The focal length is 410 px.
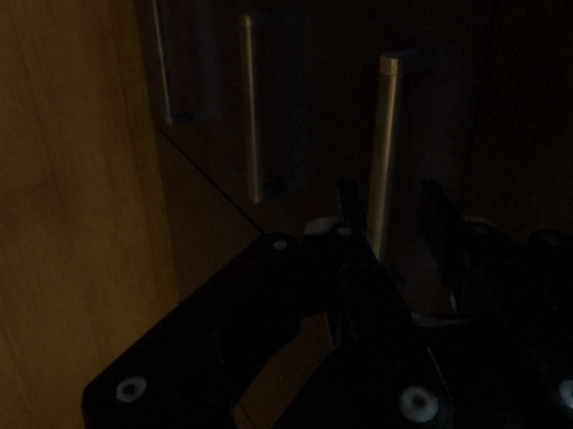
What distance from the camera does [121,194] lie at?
0.901 meters

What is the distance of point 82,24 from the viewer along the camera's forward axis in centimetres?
69.5

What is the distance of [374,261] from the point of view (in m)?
0.105

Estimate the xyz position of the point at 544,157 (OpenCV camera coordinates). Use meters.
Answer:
(0.119, -0.027, 0.169)

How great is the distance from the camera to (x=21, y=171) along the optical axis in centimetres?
78.1

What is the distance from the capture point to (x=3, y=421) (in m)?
1.036

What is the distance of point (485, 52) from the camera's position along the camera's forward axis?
0.175m

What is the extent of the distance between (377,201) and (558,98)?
0.365ft

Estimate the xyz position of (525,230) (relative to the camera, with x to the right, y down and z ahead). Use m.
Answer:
(0.121, 0.006, 0.193)

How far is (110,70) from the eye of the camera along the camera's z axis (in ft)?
2.485

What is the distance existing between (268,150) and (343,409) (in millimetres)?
343

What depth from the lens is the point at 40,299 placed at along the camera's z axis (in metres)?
0.933

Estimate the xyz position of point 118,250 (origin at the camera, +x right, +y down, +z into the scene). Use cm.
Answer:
(-33.7, 5.0, 96.7)

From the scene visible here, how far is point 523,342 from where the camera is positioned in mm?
76

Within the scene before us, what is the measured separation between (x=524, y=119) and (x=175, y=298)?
104.4 cm

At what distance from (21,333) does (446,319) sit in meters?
1.021
